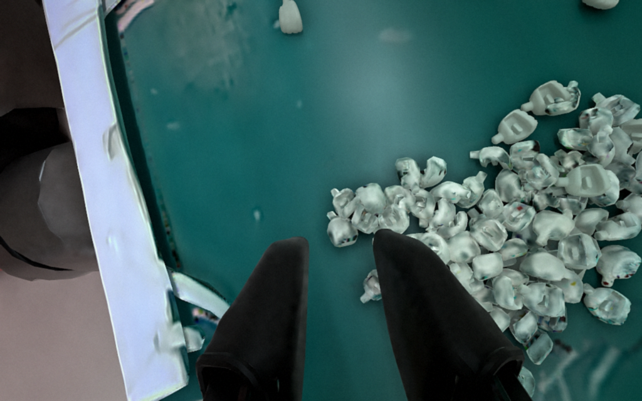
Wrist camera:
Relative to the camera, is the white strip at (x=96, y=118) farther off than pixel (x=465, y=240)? Yes.
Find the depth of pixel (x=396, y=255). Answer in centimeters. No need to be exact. 8 centimeters.
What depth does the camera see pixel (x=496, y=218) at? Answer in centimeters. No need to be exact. 13 centimeters.
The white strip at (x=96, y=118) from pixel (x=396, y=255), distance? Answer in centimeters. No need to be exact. 15 centimeters.
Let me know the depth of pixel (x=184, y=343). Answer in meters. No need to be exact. 0.14 meters.
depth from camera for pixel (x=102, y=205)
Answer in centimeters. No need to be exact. 16 centimeters.
